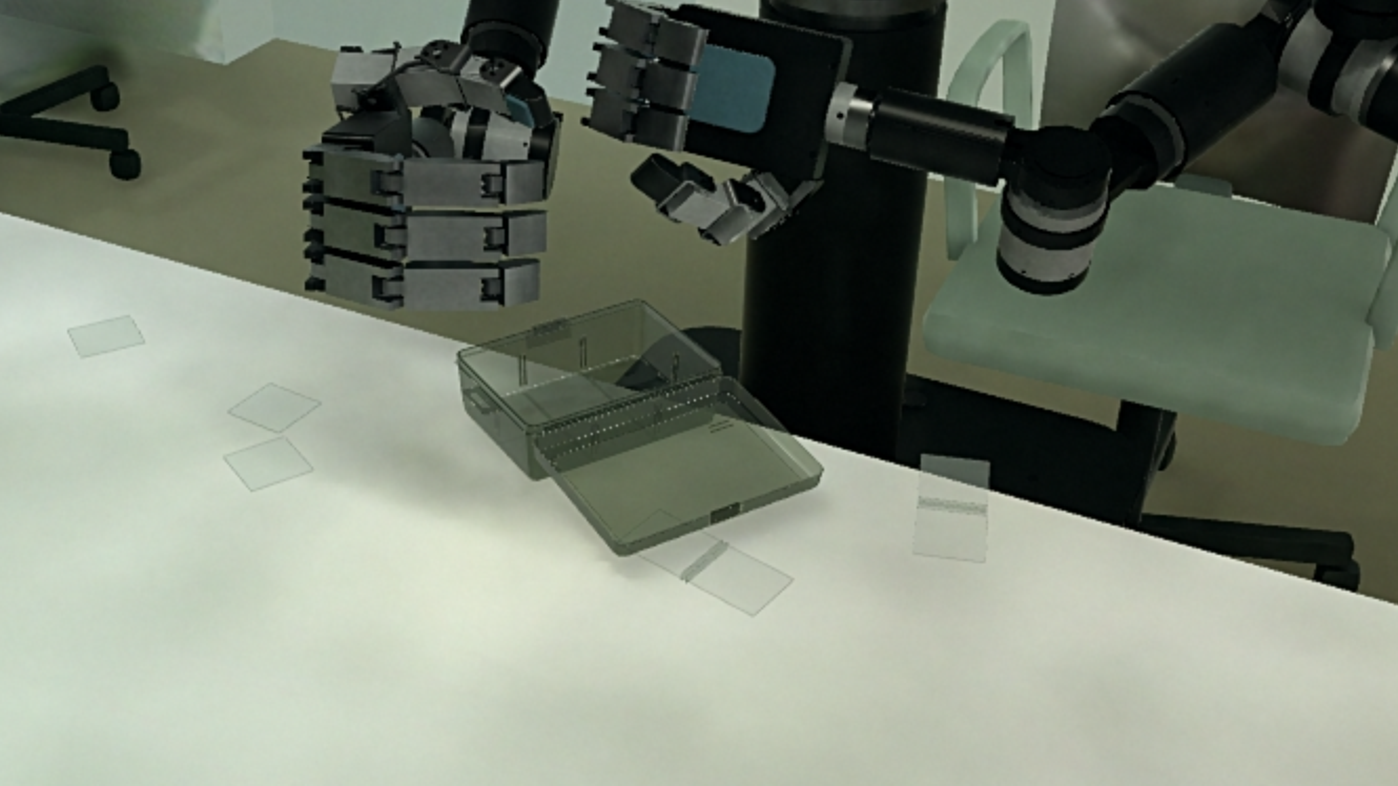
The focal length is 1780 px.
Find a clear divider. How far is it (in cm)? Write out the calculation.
Position in the image: (955, 505)
Edge pixels: (917, 505), (987, 511)
Apparent size = √((987 − 917)² + (511 − 505)²) = 70 px
True size ≈ 4.7 cm
Depth = focal length × true size ÷ apparent size = 1780 × 4.7 ÷ 70 = 119.5 cm
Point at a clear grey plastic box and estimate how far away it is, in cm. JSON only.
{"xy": [600, 370], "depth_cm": 135.8}
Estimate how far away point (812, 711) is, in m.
1.04
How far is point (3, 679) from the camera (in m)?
1.06
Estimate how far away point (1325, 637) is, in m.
1.10
